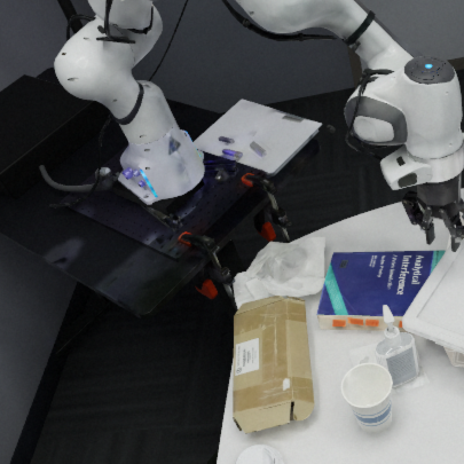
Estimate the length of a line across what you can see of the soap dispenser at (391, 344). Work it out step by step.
True span: about 7.2 cm
Opposite edges: (374, 353), (411, 335)
Span in pixels = sqrt((411 - 374)^2 + (353 - 335)^2) = 41 px
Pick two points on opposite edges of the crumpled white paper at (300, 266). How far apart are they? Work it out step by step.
True span: about 14.4 cm
Opposite edges: (262, 266), (324, 266)
Span in pixels = 324 - 262 = 62 px
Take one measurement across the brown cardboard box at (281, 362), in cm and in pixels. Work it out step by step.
True span: about 15.2 cm
Opposite edges: (233, 367), (310, 360)
Span in pixels = sqrt((310 - 233)^2 + (367 - 360)^2) = 77 px
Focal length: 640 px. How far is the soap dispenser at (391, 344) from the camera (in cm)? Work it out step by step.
Distance from the camera = focal length * true span / span in pixels = 640 * 7.2 / 41 = 112.4 cm
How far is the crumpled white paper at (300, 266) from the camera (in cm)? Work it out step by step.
Distance from the camera = focal length * true span / span in pixels = 640 * 14.4 / 62 = 148.6 cm
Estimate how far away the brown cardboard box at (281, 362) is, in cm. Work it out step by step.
Distance from the camera = focal length * true span / span in pixels = 640 * 15.2 / 77 = 126.3 cm
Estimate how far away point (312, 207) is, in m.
2.721
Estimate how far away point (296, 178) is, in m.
2.883
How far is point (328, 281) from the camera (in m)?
1.362
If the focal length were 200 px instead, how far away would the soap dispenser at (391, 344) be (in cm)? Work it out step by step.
Distance from the camera = focal length * true span / span in pixels = 200 * 7.2 / 41 = 35.1 cm
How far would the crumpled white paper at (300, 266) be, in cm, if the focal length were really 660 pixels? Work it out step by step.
Distance from the camera = focal length * true span / span in pixels = 660 * 14.4 / 62 = 153.3 cm
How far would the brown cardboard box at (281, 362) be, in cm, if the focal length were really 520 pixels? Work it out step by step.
Distance from the camera = focal length * true span / span in pixels = 520 * 15.2 / 77 = 102.6 cm
